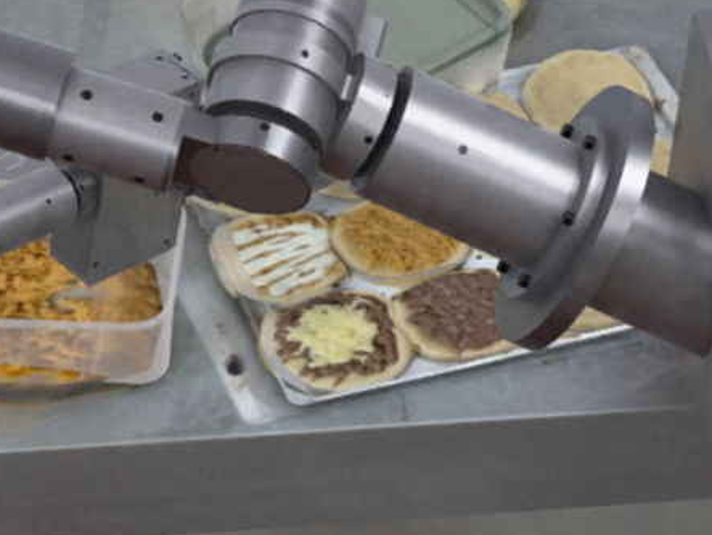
### Is the distance from the camera to the spot at pixel x=494, y=150 greater than the distance to the silver baking tray near x=246, y=288? Return JSON.
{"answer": false}

### Looking from the camera, how much further away is the spot at pixel x=193, y=485 than the spot at pixel x=696, y=351 (m)? Return JSON.
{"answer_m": 0.47}

### How far from the camera would you say the spot at pixel x=482, y=384 is (m)? Return JSON.
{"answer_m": 2.57}

